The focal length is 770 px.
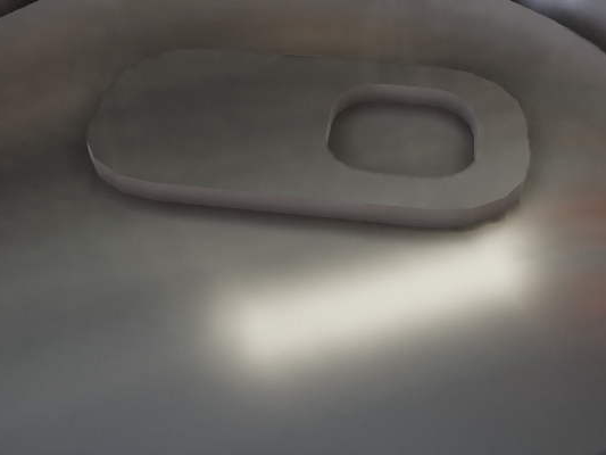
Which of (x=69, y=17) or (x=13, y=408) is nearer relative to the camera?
(x=13, y=408)

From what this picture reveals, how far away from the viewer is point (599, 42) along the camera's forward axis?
51 millimetres

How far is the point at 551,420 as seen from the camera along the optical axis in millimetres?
28

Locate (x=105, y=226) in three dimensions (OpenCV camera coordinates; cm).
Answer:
(-0.9, 0.0, 3.6)

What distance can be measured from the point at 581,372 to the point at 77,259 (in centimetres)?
2.2

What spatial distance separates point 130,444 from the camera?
0.03 meters

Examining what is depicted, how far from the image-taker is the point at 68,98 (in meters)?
0.04

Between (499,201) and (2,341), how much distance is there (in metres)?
0.02

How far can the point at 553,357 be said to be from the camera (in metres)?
0.03

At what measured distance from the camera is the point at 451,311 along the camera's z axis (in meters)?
0.03

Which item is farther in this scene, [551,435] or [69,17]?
[69,17]

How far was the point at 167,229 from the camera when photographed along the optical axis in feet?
0.12

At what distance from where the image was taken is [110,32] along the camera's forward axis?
49 millimetres

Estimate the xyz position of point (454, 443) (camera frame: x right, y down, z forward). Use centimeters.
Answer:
(0.5, 0.8, 2.8)

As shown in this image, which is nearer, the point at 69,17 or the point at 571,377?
the point at 571,377

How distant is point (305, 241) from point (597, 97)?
20 millimetres

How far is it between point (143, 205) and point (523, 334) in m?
0.02

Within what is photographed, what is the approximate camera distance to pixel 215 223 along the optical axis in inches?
1.41

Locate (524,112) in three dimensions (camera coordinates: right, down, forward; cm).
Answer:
(1.2, -0.6, 4.2)
